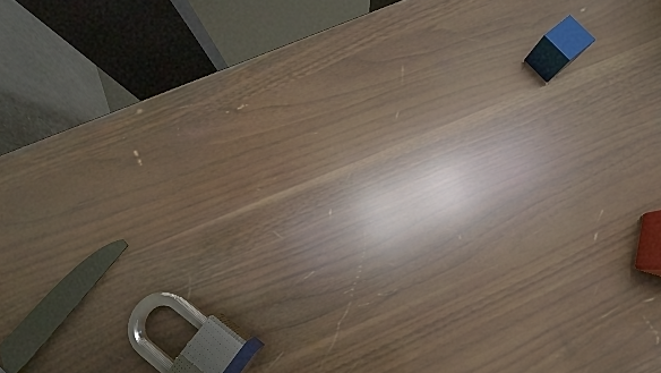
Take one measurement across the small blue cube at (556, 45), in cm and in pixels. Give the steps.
Physical size ≈ 2.6 cm
Edges: (545, 34), (571, 62)
Size in pixels = sqrt((571 - 545)^2 + (62 - 34)^2) = 38 px
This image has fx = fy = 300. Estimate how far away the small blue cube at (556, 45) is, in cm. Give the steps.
Depth = focal length * physical size / size in pixels = 300 * 2.6 / 38 = 20.5 cm
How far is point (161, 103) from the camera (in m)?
0.229
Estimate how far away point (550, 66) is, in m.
0.216
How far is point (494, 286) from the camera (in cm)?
20.7
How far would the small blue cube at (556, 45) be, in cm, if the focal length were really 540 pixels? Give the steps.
Depth = focal length * physical size / size in pixels = 540 * 2.6 / 38 = 36.9 cm
